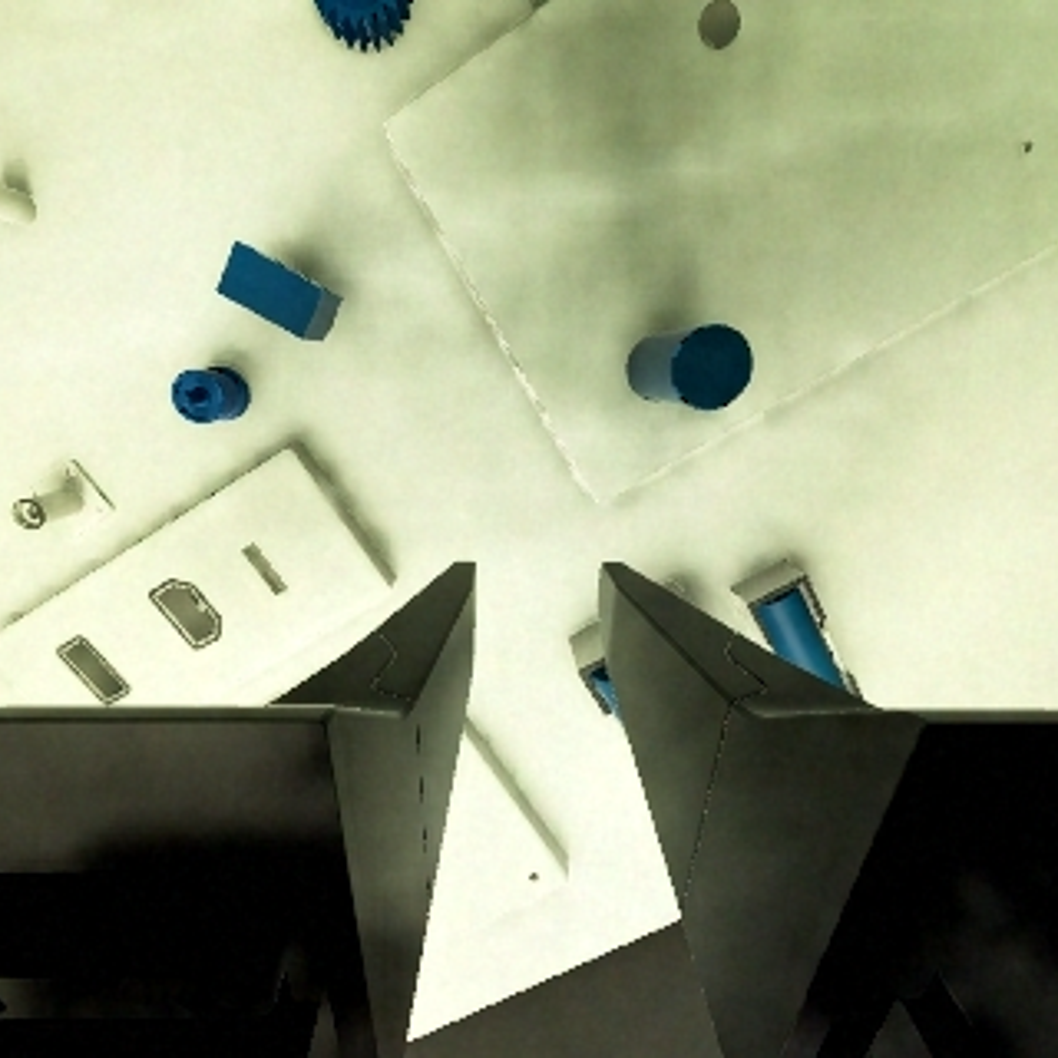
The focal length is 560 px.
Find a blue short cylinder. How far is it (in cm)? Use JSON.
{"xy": [672, 368], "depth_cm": 10.8}
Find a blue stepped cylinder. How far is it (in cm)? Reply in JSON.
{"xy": [206, 405], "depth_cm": 14.4}
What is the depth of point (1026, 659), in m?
0.186
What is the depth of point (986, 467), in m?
0.167
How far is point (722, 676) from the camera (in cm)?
6.6
